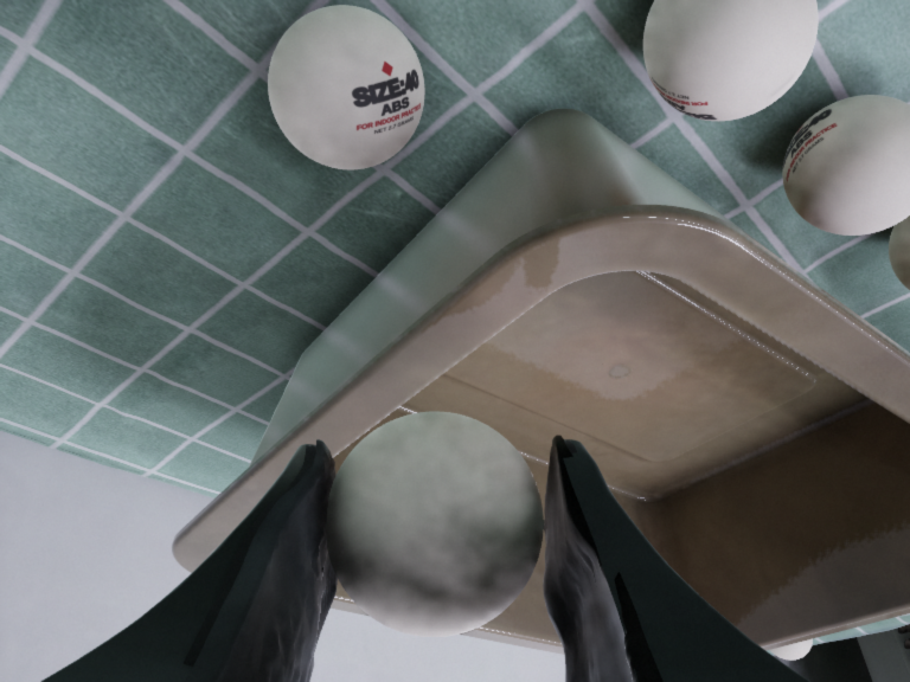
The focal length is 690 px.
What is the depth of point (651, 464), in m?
0.388
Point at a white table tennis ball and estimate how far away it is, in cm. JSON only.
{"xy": [411, 554], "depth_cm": 10.9}
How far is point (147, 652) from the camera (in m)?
0.081
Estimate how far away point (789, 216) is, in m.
0.244
